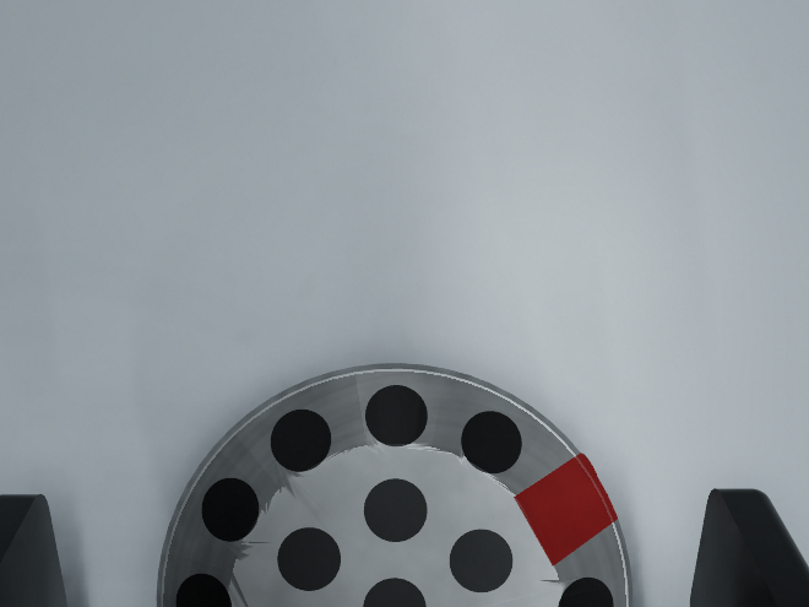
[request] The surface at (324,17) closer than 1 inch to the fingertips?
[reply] No
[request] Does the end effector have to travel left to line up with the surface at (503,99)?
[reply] No
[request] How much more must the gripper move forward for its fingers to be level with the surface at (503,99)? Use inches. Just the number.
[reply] 2.1
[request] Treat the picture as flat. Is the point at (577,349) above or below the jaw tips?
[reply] Above
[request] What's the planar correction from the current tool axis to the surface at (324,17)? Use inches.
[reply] left by 0.4; up by 2.1
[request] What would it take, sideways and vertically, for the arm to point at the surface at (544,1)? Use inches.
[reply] right by 1.0; up by 2.2
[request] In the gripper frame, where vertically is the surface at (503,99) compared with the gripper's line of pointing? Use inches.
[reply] up by 1.7
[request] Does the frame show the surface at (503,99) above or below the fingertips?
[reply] Above
